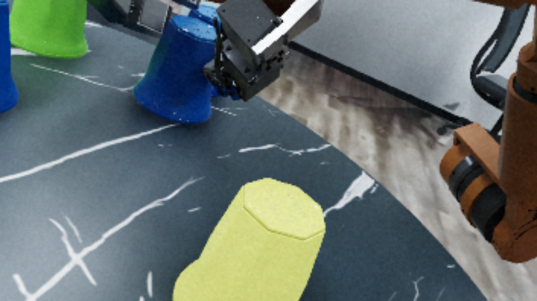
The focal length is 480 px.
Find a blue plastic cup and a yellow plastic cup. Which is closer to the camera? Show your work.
Blue plastic cup: at (178, 99), depth ≈ 42.2 cm
Yellow plastic cup: at (274, 263), depth ≈ 23.3 cm
Comparison: 23.3 < 42.2
Closer: yellow plastic cup
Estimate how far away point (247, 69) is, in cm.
30.6
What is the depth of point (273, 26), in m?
0.27
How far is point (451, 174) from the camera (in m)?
0.58
